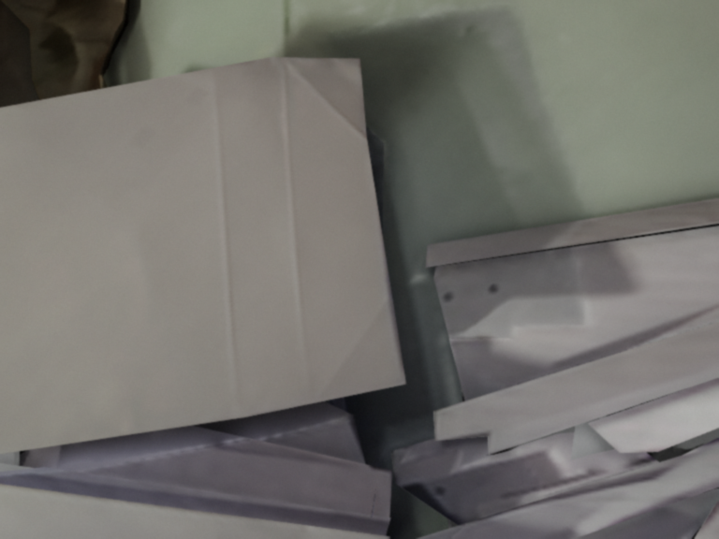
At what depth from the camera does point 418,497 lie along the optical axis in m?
0.231

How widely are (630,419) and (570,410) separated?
0.022m

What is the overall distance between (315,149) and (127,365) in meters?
0.117

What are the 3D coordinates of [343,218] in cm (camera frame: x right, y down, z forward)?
(-0.7, -2.2, 20.2)

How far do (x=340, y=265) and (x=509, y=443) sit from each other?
0.104m

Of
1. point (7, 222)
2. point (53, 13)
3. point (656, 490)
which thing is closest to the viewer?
point (656, 490)

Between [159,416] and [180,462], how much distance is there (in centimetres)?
5.0

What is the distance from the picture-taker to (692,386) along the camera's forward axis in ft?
0.585

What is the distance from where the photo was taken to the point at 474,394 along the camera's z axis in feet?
0.805

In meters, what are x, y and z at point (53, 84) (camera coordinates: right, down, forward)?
(-0.203, -0.123, 0.312)

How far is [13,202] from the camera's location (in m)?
0.192

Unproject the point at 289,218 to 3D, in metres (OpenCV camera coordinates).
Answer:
(-0.030, -0.022, 0.199)

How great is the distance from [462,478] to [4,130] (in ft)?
0.840

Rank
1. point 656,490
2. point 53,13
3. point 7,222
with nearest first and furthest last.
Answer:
point 656,490 → point 7,222 → point 53,13

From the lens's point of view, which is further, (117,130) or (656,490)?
(117,130)

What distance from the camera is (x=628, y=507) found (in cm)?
16.6

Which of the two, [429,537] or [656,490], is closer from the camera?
[656,490]

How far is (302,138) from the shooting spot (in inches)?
7.94

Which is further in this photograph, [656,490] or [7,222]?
[7,222]

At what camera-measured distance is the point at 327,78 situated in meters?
0.206

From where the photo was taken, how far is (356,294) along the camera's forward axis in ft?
0.653

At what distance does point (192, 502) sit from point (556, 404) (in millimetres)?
159

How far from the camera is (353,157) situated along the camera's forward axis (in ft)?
0.674
